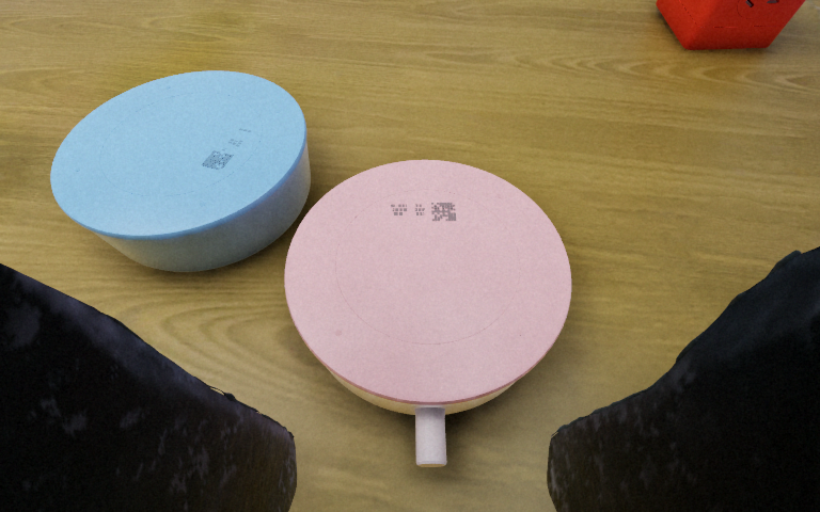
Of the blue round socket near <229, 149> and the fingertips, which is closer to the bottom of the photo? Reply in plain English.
The fingertips are closer to the bottom edge than the blue round socket near <229, 149>.
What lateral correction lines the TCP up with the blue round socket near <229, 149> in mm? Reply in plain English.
79 millimeters to the left.
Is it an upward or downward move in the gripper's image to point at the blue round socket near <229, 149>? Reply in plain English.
Nudge it up.
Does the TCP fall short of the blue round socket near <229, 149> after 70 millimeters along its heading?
yep
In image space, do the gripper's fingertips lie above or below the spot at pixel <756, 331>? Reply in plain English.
In the 2D image, the gripper's fingertips are below the spot at pixel <756, 331>.
